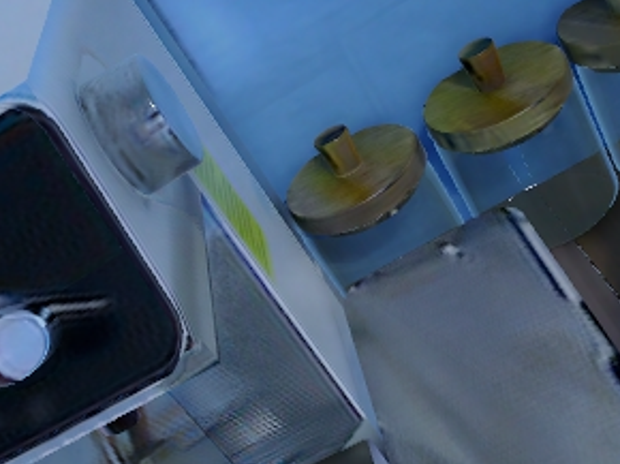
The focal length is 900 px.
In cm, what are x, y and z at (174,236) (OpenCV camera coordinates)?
(-4.6, 0.1, 30.3)

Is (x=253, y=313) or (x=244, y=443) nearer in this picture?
(x=253, y=313)

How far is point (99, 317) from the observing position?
0.26 m

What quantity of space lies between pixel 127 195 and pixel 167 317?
45 mm

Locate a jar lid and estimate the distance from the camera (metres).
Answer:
(537, 75), 0.531 metres

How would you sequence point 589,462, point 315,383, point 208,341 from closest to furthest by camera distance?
point 208,341
point 589,462
point 315,383

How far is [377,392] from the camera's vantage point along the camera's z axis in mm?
461

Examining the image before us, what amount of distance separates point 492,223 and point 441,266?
0.127ft

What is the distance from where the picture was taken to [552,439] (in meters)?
0.39

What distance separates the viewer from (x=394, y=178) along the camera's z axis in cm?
52.9

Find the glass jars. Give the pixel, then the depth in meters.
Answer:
[565,152], 0.539 meters

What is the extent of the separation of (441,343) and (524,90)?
6.41 inches

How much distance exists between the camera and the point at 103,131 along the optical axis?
10.81 inches

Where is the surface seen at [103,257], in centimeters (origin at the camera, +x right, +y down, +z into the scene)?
(-5.9, 0.7, 25.3)

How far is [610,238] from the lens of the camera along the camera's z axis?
1.832 feet

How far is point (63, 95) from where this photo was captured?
0.886 feet

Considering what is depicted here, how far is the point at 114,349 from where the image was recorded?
0.26 metres

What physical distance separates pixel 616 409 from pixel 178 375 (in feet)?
0.66

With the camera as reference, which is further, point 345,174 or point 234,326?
point 345,174
